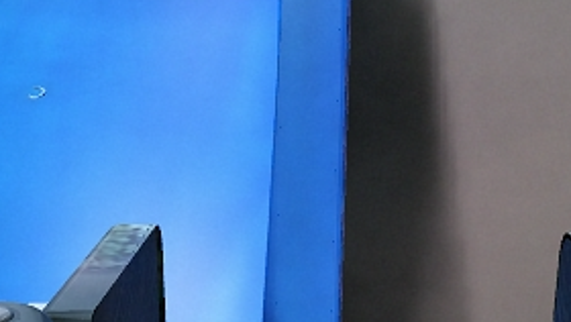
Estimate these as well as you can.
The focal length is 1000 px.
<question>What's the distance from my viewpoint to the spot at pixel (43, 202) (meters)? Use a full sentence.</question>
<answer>From where the picture was taken, the spot at pixel (43, 202) is about 0.352 m away.</answer>
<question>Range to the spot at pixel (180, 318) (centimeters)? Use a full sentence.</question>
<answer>The spot at pixel (180, 318) lies at roughly 30.9 cm from the camera.</answer>
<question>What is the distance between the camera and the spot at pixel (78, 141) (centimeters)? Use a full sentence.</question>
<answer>In camera coordinates, the spot at pixel (78, 141) has a depth of 37.7 cm.</answer>
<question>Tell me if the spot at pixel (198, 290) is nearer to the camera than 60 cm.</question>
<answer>Yes.</answer>
